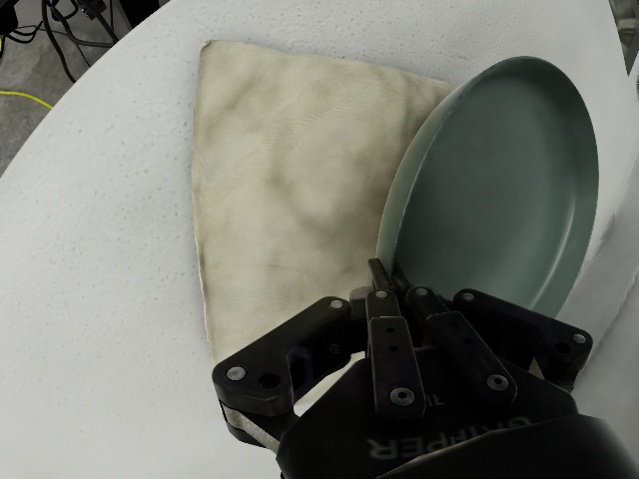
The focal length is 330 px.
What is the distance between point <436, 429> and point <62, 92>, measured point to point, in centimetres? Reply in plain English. Close to 116.4 centimetres.
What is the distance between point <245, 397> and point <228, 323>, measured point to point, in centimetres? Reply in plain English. Close to 15.0 centimetres.
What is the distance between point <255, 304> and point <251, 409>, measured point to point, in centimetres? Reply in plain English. Close to 14.4 centimetres.
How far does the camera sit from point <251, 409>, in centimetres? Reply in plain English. I'd say 7.9 centimetres.
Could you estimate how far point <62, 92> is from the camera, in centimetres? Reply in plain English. Roughly 71.6 centimetres from the viewpoint.
